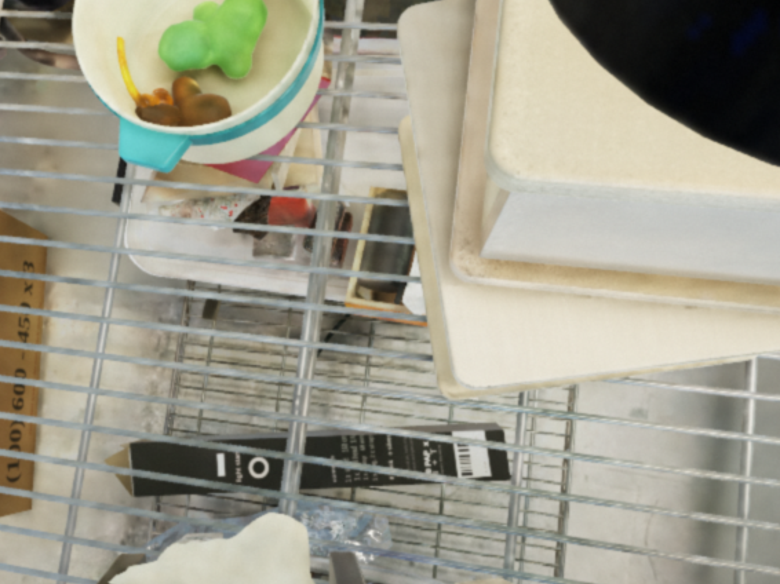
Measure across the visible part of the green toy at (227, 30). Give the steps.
True size ≈ 4.6 cm
Edge pixels: (173, 24), (260, 35)
Apparent size = √((260 - 173)² + (35 - 24)²) = 88 px
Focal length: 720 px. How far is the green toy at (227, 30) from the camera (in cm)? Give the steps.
Distance = focal length × true size / apparent size = 720 × 4.6 / 88 = 37.6 cm
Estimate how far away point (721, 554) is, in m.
0.975
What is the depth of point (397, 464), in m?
0.813
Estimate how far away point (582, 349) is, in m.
0.252
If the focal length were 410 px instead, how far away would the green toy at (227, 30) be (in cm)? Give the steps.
Distance = focal length × true size / apparent size = 410 × 4.6 / 88 = 21.4 cm
